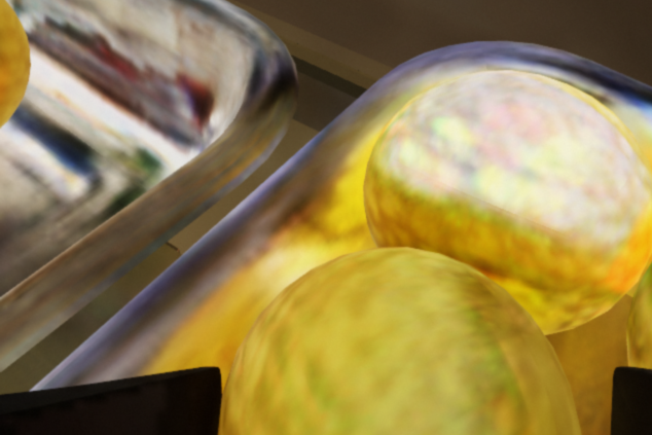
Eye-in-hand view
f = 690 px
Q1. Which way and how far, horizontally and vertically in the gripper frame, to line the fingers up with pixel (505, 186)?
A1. It's 1.5 centimetres right and 3.2 centimetres up in the gripper's frame.

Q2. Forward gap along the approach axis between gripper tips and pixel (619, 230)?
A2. It's 1.6 centimetres.

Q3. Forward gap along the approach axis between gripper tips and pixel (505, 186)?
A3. It's 1.4 centimetres.

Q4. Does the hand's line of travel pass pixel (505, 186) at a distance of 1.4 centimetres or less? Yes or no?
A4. no

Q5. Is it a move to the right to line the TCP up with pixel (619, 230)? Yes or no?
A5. yes

